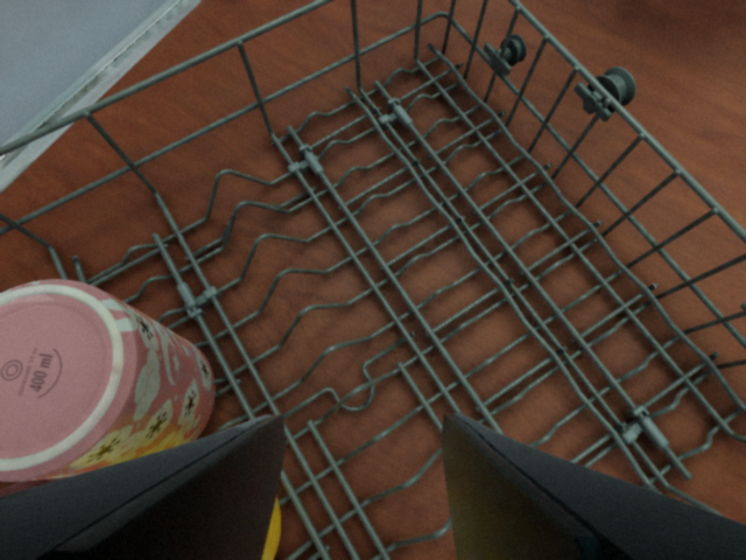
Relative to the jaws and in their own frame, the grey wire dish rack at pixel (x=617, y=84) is 5.9 inches to the right, 2.3 inches up and 7.9 inches forward.
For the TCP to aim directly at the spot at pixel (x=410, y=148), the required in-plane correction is 1.3 inches to the right and 0.0 inches up.
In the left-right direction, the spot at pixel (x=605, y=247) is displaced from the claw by 6.7 inches to the right.
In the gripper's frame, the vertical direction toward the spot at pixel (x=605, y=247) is down.
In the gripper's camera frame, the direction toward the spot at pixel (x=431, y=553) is down.
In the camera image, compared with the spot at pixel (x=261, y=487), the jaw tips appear higher.
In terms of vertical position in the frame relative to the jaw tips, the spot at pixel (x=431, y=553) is further down.
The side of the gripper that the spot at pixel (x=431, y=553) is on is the right.
